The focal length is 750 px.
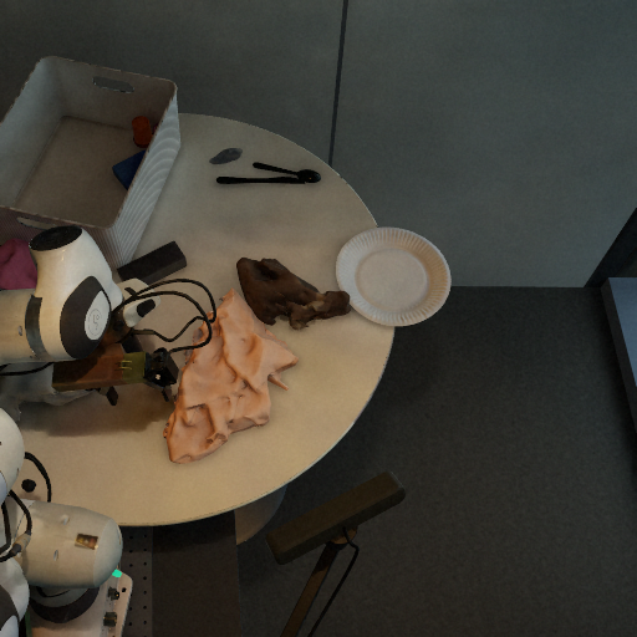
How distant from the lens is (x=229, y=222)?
1535 mm

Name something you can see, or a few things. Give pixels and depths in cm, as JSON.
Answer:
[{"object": "black spoon", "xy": [305, 177], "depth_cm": 159.2}, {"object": "black plastic knife", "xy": [280, 179], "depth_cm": 159.4}, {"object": "orange tub", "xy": [139, 131], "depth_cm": 157.4}, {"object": "peach orange clothing", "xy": [229, 406], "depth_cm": 128.1}, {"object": "white paper plate", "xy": [383, 273], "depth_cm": 149.0}, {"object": "dark gray block", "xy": [157, 268], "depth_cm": 143.6}]

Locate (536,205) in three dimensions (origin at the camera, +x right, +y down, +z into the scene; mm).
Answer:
(694, -358, 2377)

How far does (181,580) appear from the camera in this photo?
1384mm

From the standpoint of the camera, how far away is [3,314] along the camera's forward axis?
934 mm

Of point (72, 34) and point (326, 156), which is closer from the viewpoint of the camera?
point (72, 34)

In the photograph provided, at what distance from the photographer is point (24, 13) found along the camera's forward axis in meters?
1.70

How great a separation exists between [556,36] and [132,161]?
1.05 m

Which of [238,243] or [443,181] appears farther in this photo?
[443,181]

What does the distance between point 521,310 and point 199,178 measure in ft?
5.13

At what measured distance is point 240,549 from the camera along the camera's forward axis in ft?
7.48

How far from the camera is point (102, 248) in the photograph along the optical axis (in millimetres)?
1384

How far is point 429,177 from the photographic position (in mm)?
2240

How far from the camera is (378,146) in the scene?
211.6 centimetres

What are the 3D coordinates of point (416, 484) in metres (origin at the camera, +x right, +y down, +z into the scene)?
(0.315, 0.536, 2.412)

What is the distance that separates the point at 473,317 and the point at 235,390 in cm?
160.9

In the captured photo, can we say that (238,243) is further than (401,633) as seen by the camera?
No

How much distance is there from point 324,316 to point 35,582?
0.67 meters
